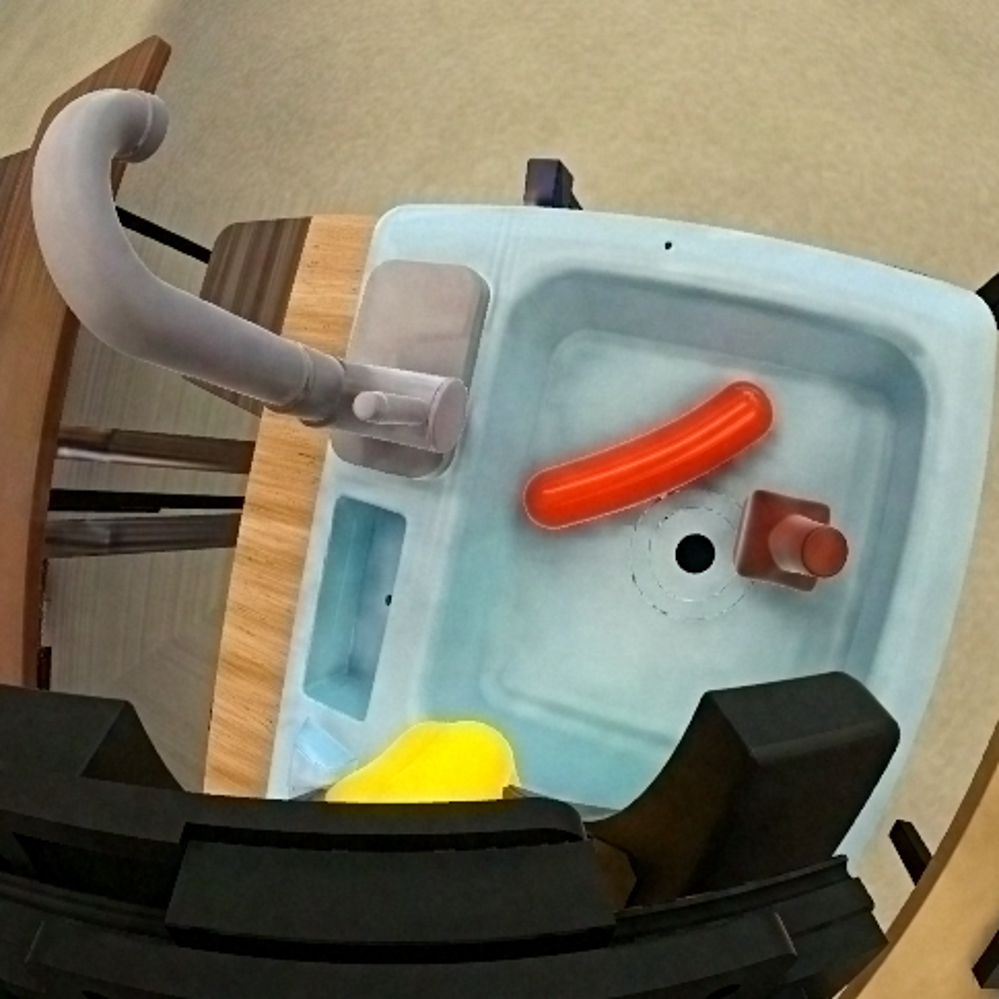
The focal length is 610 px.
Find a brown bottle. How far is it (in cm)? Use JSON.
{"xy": [783, 548], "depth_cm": 16.3}
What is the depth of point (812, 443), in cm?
23.0
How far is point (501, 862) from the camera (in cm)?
3.6
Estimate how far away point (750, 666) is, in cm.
23.7
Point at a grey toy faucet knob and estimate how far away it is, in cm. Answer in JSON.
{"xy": [382, 412], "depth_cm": 16.0}
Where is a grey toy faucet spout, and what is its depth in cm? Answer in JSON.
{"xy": [93, 260], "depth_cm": 11.2}
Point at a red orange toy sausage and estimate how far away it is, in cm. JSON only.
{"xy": [653, 466], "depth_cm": 23.4}
